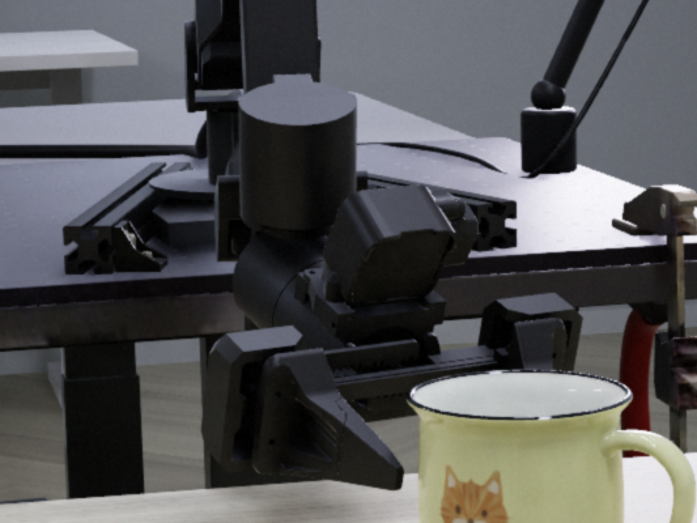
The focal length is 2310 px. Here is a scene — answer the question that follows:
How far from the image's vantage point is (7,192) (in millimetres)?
1781

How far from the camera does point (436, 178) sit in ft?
5.89

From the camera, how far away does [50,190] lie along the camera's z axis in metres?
1.79

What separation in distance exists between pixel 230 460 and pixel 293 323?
0.09m

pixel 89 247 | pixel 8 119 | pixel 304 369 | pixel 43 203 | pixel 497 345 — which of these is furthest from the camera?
pixel 8 119

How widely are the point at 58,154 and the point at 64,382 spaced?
1.632 ft

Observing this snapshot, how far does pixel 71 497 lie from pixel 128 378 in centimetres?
14.5

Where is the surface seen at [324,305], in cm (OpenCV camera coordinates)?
(-1.1, 2.0, 107.0)

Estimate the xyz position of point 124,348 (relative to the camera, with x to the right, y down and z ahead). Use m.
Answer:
(-0.243, 0.094, 2.510)

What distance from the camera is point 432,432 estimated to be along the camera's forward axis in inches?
38.02

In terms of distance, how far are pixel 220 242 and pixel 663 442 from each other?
1.050ft

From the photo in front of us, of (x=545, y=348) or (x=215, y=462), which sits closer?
(x=545, y=348)

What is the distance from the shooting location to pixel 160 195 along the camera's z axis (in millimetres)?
1570

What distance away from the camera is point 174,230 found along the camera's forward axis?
4.871 feet

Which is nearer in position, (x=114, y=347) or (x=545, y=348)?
(x=545, y=348)

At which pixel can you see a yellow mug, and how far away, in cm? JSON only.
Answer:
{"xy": [480, 473], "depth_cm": 94.9}

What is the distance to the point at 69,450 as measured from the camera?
2511 mm

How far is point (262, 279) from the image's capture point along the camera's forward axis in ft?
3.71
